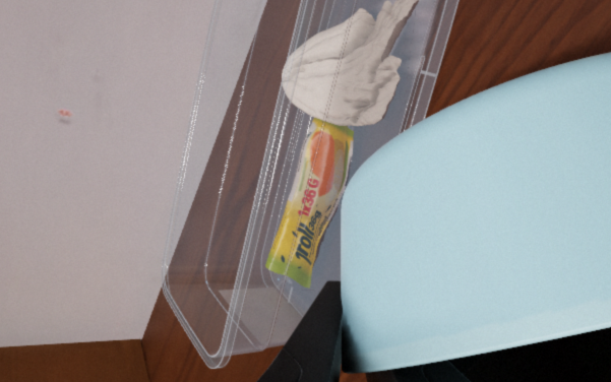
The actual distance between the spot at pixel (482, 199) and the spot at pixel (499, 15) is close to 9.5 inches.
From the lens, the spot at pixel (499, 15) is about 11.5 inches away.
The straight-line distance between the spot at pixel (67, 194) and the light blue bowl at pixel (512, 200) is 23.3 inches.
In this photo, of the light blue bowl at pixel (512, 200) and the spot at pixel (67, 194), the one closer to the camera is the light blue bowl at pixel (512, 200).
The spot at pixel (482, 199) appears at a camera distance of 3.5 inches.
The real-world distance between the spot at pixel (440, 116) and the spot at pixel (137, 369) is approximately 29.6 inches.
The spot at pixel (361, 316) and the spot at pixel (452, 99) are 9.4 inches apart.
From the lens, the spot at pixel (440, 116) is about 4.0 inches away.
